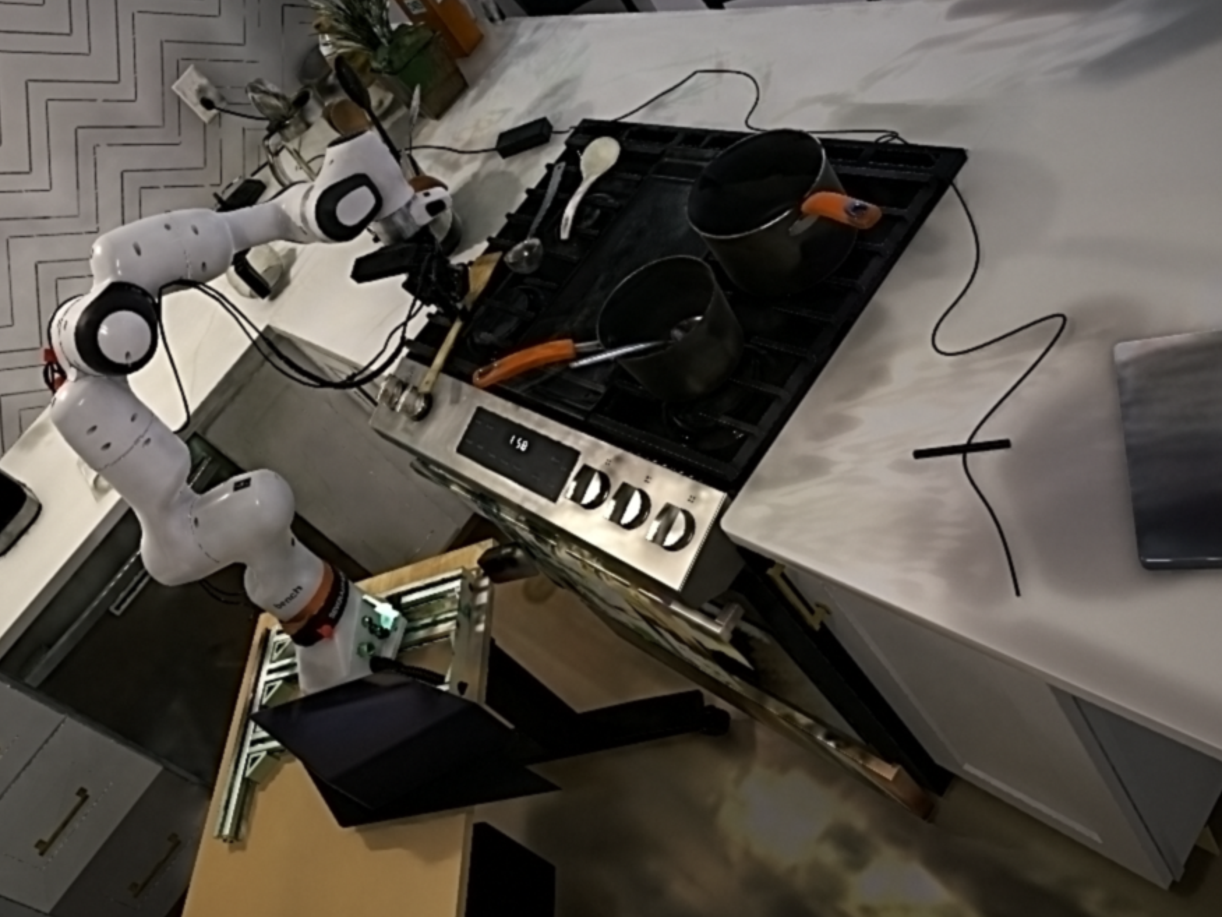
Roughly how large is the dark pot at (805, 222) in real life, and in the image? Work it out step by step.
Real size ~ 18.0 cm
Edge pixels: (719, 262), (829, 165)
Apparent size = sqrt((829 - 719)**2 + (262 - 165)**2) = 147 px
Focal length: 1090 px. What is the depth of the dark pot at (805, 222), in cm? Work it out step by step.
Distance from the camera = focal length * real size / apparent size = 1090 * 18.0 / 147 = 133.5 cm
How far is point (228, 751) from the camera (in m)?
1.863
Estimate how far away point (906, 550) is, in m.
1.144
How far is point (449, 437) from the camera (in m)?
1.724
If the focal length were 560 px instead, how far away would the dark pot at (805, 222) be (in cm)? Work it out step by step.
Distance from the camera = focal length * real size / apparent size = 560 * 18.0 / 147 = 68.6 cm
